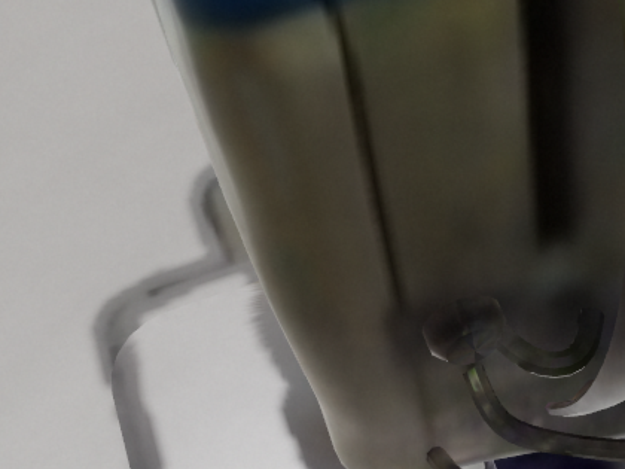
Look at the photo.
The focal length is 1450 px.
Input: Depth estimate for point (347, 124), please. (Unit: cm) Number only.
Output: 14.2
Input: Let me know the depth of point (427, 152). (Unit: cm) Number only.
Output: 14.9
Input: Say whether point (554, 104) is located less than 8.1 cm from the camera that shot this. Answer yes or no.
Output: no
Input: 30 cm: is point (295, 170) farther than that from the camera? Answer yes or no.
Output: no
